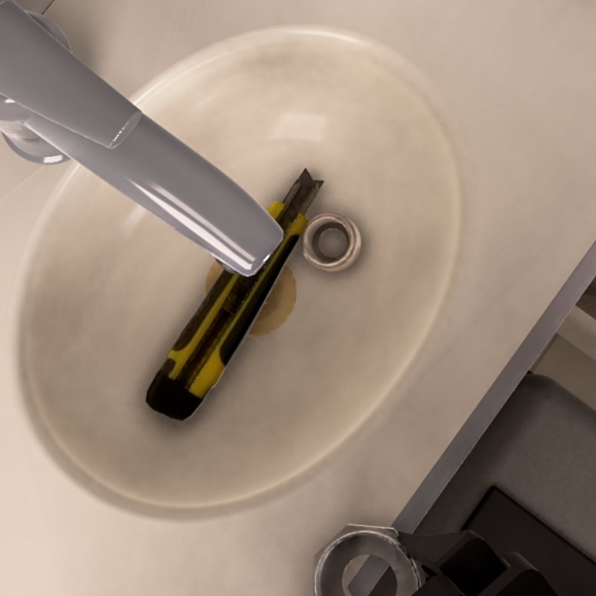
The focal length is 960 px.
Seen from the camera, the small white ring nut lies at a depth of fifty-nine centimetres.
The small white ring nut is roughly four centimetres across.
